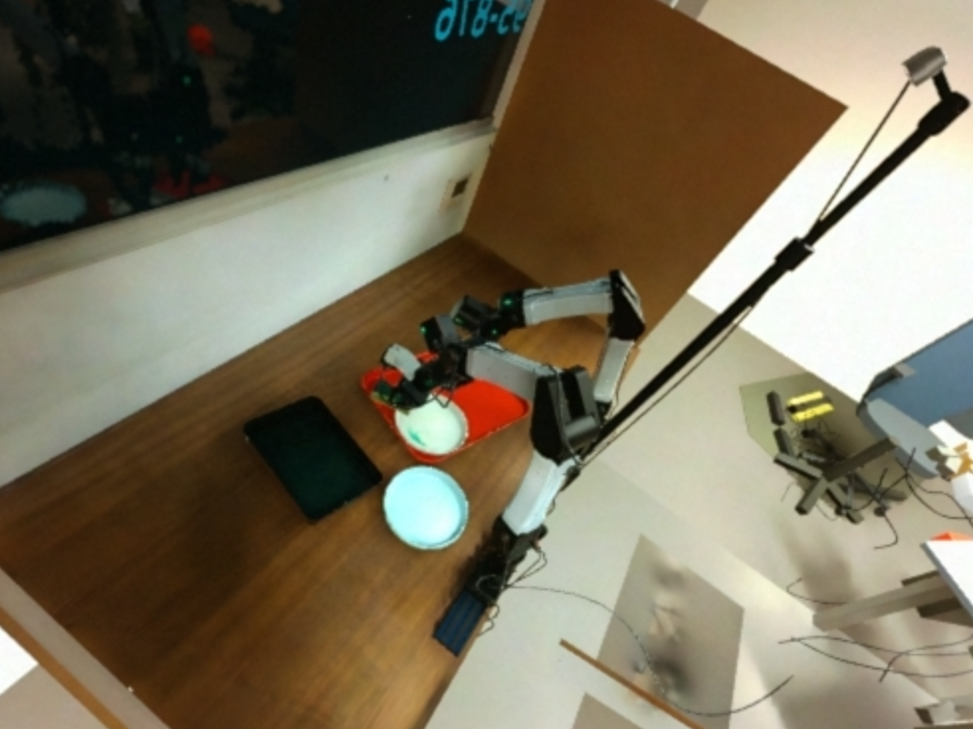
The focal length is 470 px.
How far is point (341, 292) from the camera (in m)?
1.332
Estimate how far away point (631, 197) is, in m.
1.408
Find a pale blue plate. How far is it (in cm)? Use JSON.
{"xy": [429, 520], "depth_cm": 100.6}
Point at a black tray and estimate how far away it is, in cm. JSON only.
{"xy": [282, 442], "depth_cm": 100.4}
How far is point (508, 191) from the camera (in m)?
1.602
